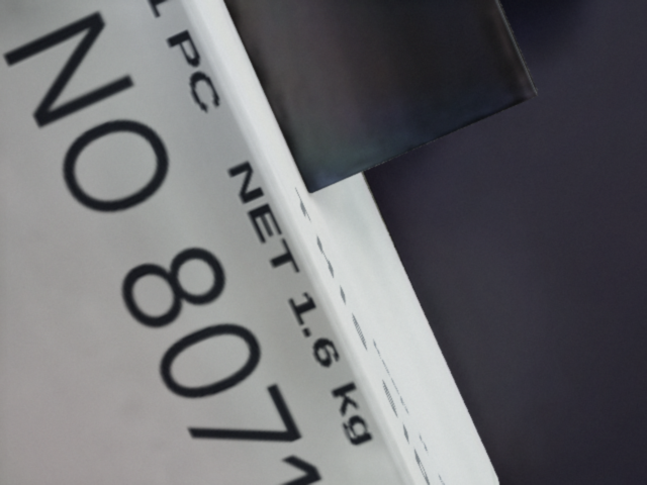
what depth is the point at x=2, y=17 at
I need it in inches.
15.1

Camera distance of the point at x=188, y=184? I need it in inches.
15.5

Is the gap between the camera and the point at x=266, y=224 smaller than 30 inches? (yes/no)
yes

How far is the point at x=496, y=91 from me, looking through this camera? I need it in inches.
17.5

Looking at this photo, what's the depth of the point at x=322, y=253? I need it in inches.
17.0

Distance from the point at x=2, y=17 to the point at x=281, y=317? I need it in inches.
4.2

